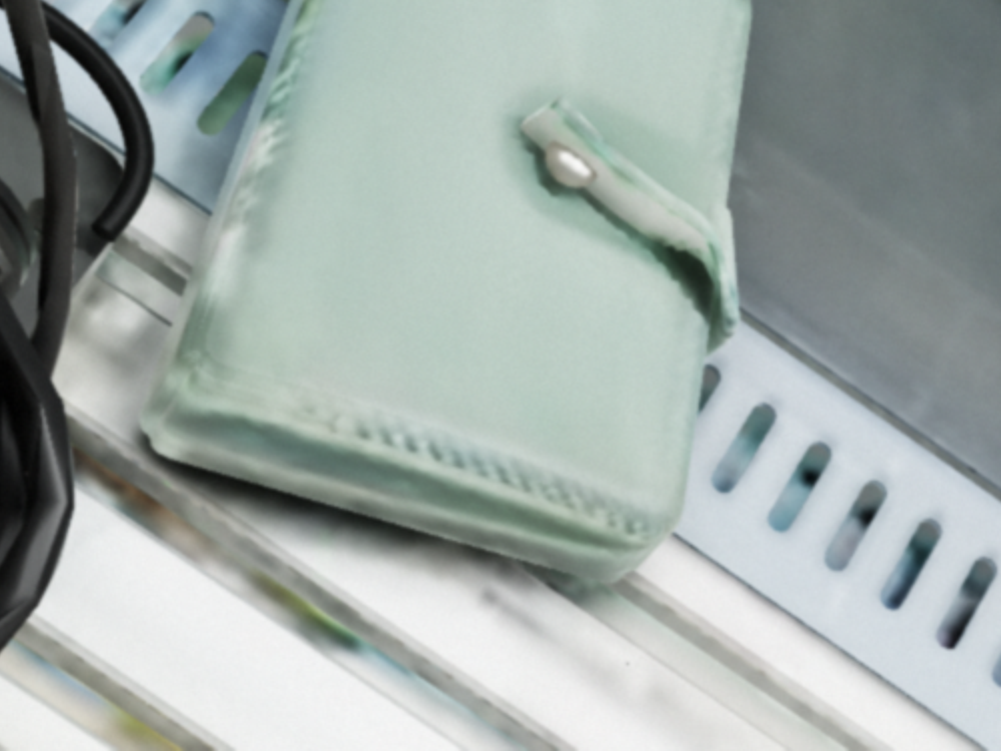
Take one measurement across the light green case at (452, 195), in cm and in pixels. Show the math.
Physical span ≈ 7.8 cm
Endpoints: (242, 133), (736, 280)
Span in pixels = √((736 - 242)² + (280 - 133)²) = 515 px
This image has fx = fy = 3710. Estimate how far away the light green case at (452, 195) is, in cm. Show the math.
Distance from the camera = focal length · physical span / span in pixels = 3710 · 7.8 / 515 = 56.2 cm
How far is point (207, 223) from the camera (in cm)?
57.6
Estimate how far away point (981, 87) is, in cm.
64.8
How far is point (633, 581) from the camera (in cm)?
57.8
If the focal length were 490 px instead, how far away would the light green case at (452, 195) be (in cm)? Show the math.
Distance from the camera = focal length · physical span / span in pixels = 490 · 7.8 / 515 = 7.4 cm
